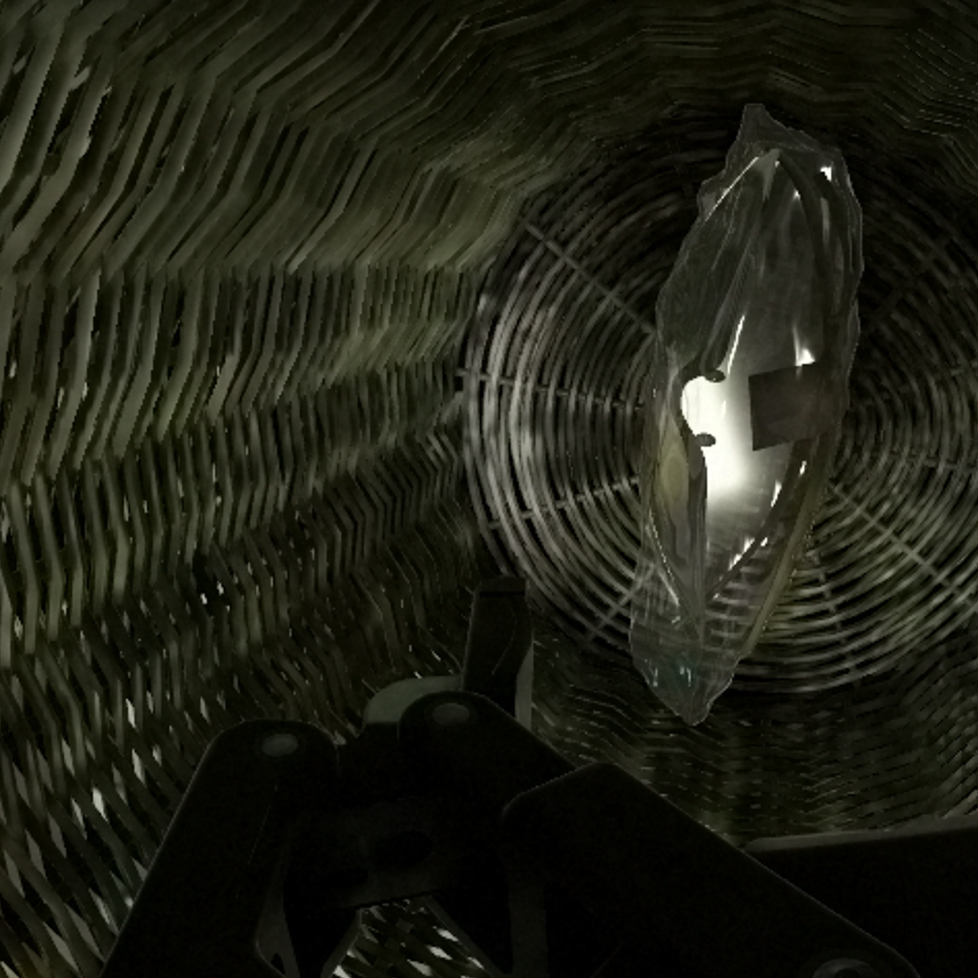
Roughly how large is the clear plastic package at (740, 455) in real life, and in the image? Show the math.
True span ~ 15.9 cm
Endpoints: (710, 708), (781, 124)
Apparent span = sqrt((781 - 710)**2 + (708 - 124)**2) = 588 px
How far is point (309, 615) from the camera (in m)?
0.224
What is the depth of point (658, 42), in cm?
22.3
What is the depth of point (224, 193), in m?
0.157
